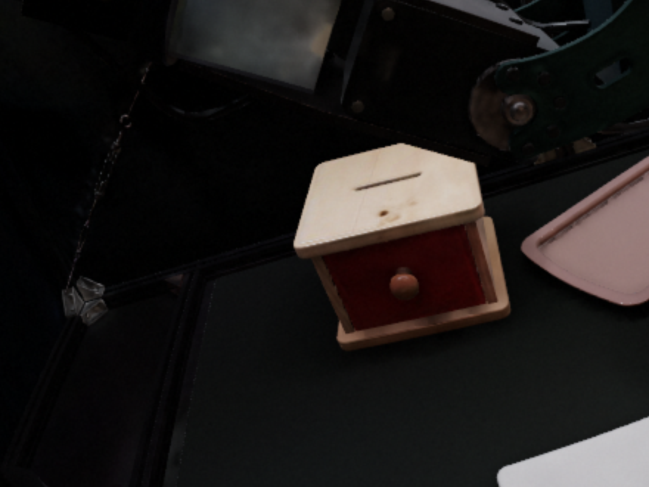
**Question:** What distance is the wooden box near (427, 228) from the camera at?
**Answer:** Roughly 0.476 m.

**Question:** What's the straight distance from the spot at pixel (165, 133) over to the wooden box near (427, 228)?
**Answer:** Roughly 0.334 m.

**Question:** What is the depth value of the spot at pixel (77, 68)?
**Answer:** Roughly 0.639 m.

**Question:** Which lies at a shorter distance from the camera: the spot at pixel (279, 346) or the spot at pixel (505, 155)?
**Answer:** The spot at pixel (505, 155).

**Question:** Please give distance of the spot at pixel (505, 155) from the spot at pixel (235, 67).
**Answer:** Roughly 0.080 m.

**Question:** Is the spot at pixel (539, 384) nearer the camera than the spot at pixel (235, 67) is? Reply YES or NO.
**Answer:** NO.

